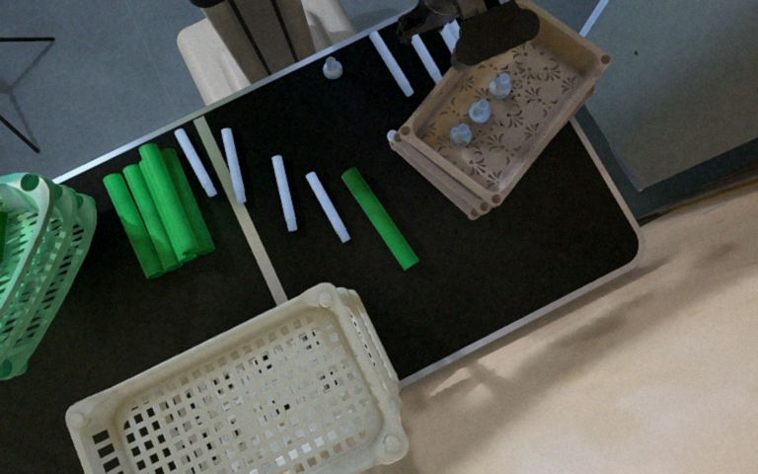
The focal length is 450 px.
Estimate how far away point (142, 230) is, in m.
0.79
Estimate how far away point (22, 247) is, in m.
0.71
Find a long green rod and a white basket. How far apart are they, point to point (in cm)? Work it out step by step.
Long green rod: at (132, 180), depth ≈ 79.3 cm
White basket: at (186, 362), depth ≈ 45.3 cm
Gap across the image ≈ 32.7 cm
Depth gap = 79.3 − 45.3 = 34.0 cm
Distance = √(gap across the image² + depth gap²) = √(32.7² + 34.0²) = 47.2 cm
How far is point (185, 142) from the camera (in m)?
0.81
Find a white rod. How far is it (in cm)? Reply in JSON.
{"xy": [425, 58], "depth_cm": 82.4}
